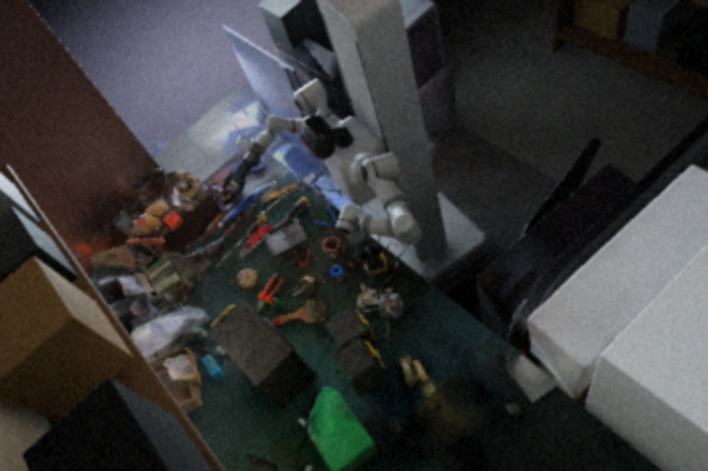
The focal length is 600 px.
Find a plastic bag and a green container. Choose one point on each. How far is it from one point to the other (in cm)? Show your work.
Plastic bag: pixel (178, 328), depth ≈ 227.4 cm
Green container: pixel (332, 411), depth ≈ 189.5 cm
Difference in the image plane ≈ 60.6 cm
Depth difference = 227.4 - 189.5 = 37.9 cm
Straight-line distance = √(difference in the image plane² + depth difference²) = √(60.6² + 37.9²) = 71.5 cm
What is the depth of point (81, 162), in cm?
233.7
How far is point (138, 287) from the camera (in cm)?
238.1
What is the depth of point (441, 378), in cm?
195.5
